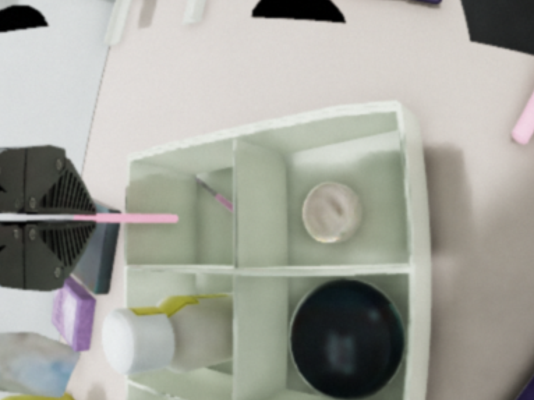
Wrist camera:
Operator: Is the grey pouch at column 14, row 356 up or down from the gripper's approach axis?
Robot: Move down.
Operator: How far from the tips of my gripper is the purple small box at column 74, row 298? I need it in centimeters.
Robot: I estimate 22.4cm.
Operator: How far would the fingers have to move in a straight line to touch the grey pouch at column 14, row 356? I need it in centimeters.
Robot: Around 28.5cm to the grey pouch.
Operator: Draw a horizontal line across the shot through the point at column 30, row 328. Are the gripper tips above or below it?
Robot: The gripper tips appear above the point at column 30, row 328 in the shot.
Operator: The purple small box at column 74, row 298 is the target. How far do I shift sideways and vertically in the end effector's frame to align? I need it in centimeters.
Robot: Move the gripper 8.3cm to the left and 9.0cm down.
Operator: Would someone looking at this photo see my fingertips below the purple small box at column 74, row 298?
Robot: No.
